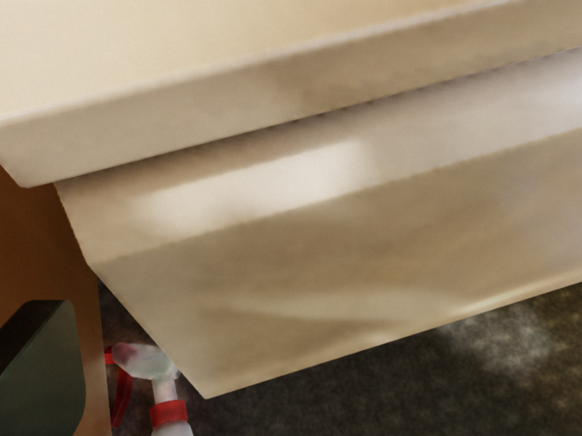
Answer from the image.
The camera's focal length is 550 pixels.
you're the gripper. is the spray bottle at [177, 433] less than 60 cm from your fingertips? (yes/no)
Yes
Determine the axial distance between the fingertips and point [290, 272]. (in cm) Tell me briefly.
0.7 cm in the pointing direction.
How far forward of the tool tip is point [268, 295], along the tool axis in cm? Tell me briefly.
Looks like 1.2 cm.
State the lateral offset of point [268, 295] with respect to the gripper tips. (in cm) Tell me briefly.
It's 1.2 cm to the left.
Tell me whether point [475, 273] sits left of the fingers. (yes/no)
No
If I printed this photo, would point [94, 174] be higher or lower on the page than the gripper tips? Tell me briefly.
Point [94, 174] is higher in the photo.
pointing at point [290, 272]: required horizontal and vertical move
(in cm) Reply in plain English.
0.8 cm to the left and 0.5 cm up in the end effector's frame.
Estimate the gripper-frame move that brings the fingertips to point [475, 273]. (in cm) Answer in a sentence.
You'd move 4.2 cm to the right, 1.2 cm down and 4.3 cm forward.
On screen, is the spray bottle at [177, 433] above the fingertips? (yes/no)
No.
